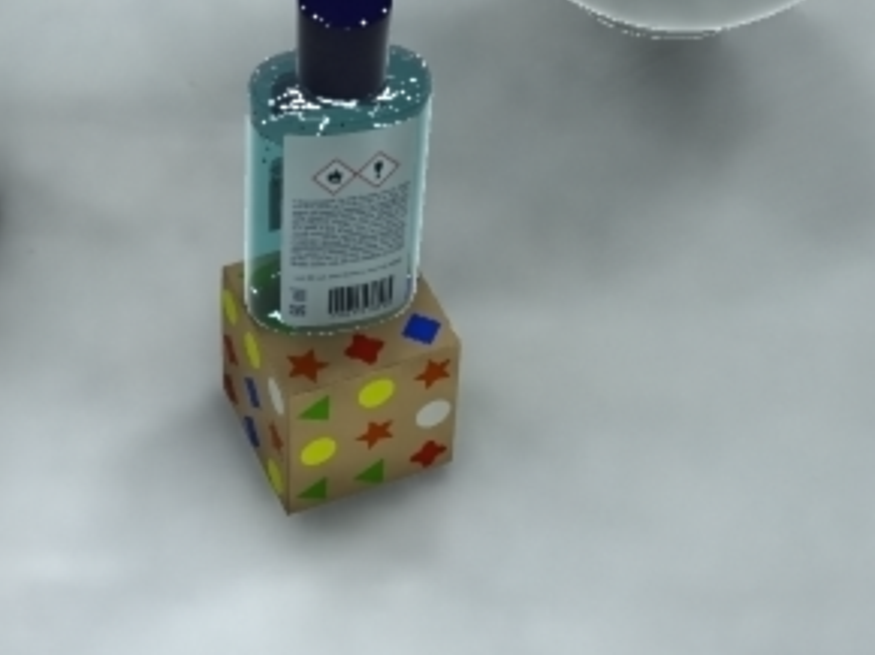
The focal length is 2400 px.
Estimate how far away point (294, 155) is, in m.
0.626
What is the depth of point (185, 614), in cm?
67.1
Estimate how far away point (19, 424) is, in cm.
71.7
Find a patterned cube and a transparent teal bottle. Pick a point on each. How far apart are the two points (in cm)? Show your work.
Patterned cube: at (324, 412), depth ≈ 67.0 cm
Transparent teal bottle: at (327, 270), depth ≈ 65.7 cm
Difference across the image ≈ 4.1 cm
Depth difference = 67.0 − 65.7 = 1.3 cm
Total distance = √(difference across the image² + depth difference²) = √(4.1² + 1.3²) = 4.3 cm
